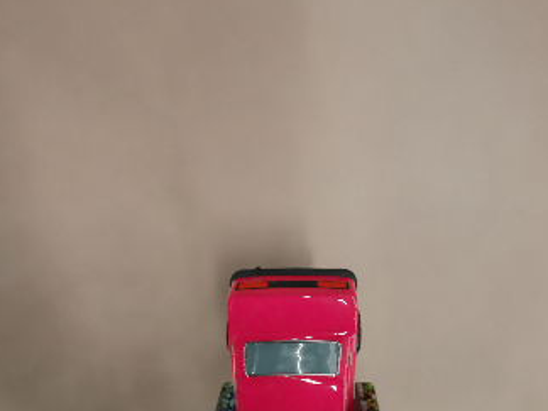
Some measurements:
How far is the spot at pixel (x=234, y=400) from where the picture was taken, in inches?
6
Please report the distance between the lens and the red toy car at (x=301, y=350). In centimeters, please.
14
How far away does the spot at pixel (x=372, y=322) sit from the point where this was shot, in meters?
0.22
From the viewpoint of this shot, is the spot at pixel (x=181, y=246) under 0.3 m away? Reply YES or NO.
YES
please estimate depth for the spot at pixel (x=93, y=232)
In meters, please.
0.22
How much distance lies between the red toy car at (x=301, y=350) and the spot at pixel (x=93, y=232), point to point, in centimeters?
14
